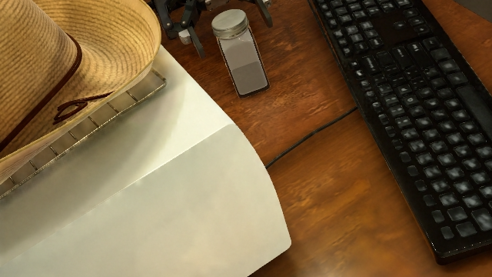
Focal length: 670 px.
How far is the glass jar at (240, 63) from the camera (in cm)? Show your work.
Real span ≈ 4.2 cm
Opposite edges: (227, 68), (260, 56)
Apparent span = √((260 - 227)² + (68 - 56)²) = 35 px
Distance = focal length × real span / apparent span = 670 × 4.2 / 35 = 80.4 cm
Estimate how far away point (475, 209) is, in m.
0.621
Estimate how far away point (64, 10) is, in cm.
65.6
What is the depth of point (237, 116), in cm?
82.8
